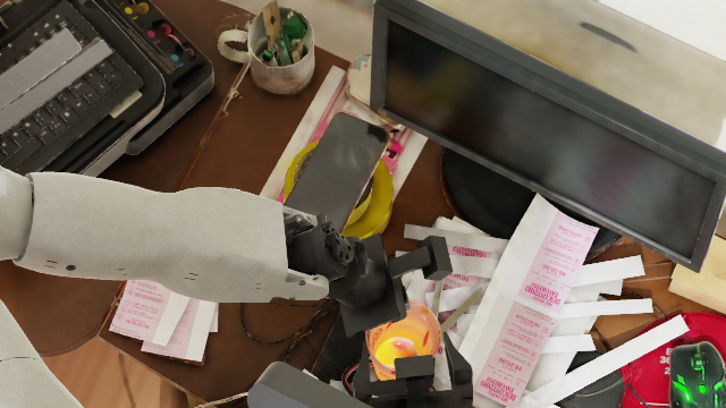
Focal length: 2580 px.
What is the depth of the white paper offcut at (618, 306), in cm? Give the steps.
True span ≈ 11.4 cm
Edges: (560, 311), (652, 304)
Apparent span = √((652 - 560)² + (311 - 304)²) = 92 px
Depth = focal length × true span / apparent span = 2580 × 11.4 / 92 = 319.7 cm
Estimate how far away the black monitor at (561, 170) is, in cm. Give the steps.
True span ≈ 44.8 cm
Edges: (371, 76), (711, 244)
Apparent span = √((711 - 371)² + (244 - 76)²) = 379 px
Depth = focal length × true span / apparent span = 2580 × 44.8 / 379 = 305.0 cm
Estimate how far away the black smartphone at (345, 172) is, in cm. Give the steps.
True span ≈ 7.7 cm
Edges: (311, 155), (367, 184)
Apparent span = √((367 - 311)² + (184 - 155)²) = 63 px
Depth = focal length × true span / apparent span = 2580 × 7.7 / 63 = 315.3 cm
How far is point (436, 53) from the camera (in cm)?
294.8
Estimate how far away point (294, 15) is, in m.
3.16
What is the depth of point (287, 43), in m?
3.18
